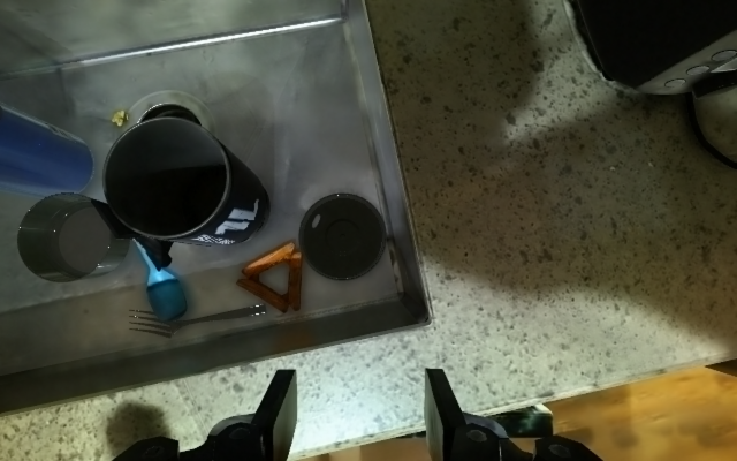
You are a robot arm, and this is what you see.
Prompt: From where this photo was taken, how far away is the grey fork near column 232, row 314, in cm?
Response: Its depth is about 46 cm.

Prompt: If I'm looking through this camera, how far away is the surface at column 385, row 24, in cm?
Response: Maybe 34 cm.

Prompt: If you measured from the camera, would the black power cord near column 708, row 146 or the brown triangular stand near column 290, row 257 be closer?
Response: the black power cord

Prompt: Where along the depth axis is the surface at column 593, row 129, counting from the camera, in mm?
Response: The surface at column 593, row 129 sits about 341 mm away.

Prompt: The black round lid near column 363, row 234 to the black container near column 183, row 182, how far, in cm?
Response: Roughly 22 cm.

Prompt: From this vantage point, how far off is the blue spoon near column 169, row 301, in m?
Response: Depth: 0.46 m.

